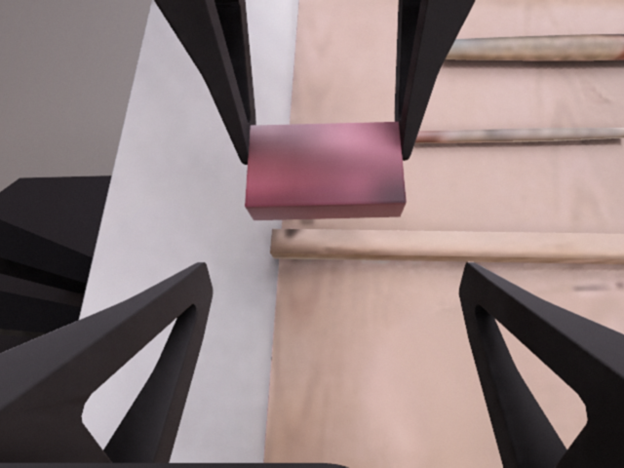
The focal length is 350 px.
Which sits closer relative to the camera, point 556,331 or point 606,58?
point 556,331

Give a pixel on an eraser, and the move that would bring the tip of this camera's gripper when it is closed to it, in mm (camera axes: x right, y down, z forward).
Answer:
(371, 179), offset (13, -35, 4)

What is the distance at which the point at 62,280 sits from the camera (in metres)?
0.666

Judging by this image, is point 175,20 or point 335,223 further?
point 335,223

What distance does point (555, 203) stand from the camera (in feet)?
0.861

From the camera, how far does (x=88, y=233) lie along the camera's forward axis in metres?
0.831

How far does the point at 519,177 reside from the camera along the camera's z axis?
10.70 inches

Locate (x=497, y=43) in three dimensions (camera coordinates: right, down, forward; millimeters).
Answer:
(161, -164, 294)

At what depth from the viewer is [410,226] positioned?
0.870 ft

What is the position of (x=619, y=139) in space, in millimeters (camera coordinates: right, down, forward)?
(256, -78, 276)

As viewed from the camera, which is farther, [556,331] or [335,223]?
[335,223]

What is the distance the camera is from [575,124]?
284mm

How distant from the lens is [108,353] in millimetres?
75

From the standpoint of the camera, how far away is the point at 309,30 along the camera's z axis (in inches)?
13.34

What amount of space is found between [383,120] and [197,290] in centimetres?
23.8

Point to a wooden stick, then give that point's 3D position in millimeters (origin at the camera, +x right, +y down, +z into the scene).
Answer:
(547, 133), at (190, -81, 271)

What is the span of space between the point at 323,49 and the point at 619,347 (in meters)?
0.334

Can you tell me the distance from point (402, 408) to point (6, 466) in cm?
21.9

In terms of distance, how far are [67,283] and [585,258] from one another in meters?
0.789
